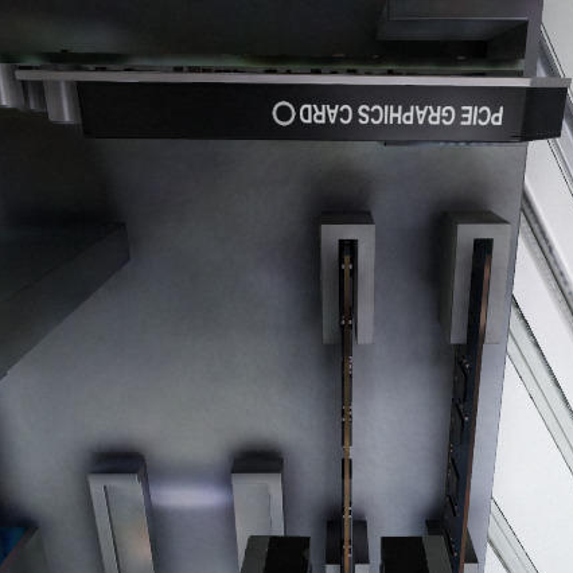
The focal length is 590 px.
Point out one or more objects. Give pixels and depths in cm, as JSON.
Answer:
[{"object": "ram", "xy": [346, 527], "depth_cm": 17.1}, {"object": "graphics card", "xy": [241, 104], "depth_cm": 9.6}]

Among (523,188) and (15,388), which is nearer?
(523,188)

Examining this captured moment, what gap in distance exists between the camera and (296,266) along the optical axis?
0.182 meters

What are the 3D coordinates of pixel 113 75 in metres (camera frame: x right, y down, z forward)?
(-0.026, -0.032, 0.095)

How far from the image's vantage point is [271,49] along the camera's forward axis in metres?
0.166

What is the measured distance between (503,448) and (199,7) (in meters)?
0.170

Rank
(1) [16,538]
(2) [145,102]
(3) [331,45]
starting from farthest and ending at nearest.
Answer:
(1) [16,538] > (3) [331,45] > (2) [145,102]

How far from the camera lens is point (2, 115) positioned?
0.177 metres

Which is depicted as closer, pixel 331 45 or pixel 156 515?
pixel 331 45

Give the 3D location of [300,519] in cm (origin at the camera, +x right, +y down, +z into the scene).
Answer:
(0.5, 8.5, 20.7)

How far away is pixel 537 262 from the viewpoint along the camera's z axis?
18.3cm

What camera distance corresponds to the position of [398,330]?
184 millimetres

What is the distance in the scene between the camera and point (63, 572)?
0.222m

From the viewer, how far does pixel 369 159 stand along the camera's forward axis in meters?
0.171

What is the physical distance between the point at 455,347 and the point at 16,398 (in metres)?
0.146

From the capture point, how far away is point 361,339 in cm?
16.3

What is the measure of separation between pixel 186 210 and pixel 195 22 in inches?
1.97

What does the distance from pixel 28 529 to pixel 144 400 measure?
2.74 inches
